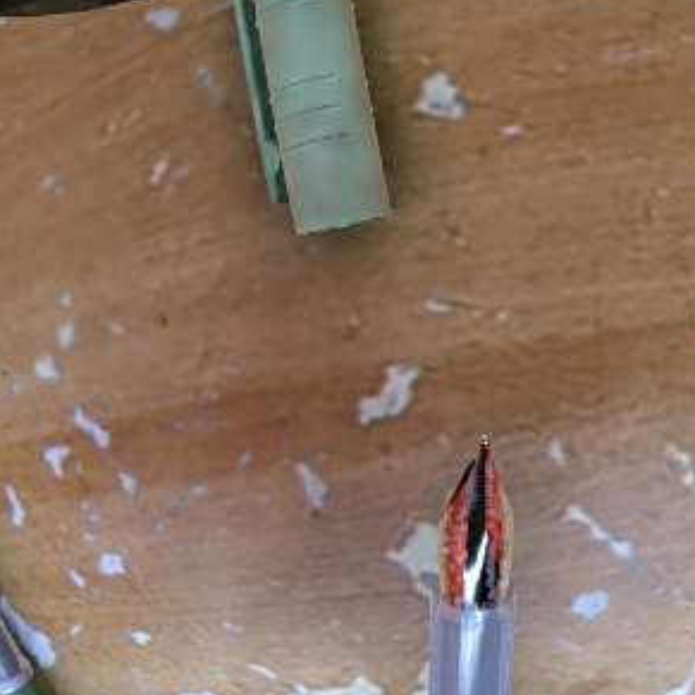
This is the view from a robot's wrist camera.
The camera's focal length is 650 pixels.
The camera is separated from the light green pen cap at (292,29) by 77 mm.
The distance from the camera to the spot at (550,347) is 91 mm.
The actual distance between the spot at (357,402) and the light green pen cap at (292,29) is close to 55 mm.
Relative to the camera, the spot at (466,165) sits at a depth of 89 mm.
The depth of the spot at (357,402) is 99 mm.
